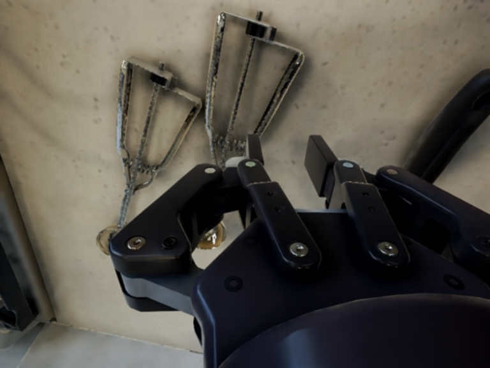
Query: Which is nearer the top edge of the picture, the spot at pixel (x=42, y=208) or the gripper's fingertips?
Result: The gripper's fingertips.
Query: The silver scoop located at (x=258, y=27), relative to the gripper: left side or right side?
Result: Left.
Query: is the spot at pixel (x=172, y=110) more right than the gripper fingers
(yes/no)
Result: No.
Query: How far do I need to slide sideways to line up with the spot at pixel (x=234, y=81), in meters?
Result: Left 0.029 m.
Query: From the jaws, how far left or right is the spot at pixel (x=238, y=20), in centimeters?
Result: Left 2.6 cm.
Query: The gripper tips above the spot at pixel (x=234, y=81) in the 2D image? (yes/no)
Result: No.
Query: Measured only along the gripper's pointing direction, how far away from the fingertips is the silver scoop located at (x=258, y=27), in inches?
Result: Around 1.6 in.
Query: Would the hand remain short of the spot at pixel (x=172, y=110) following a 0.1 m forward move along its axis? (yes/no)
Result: No.
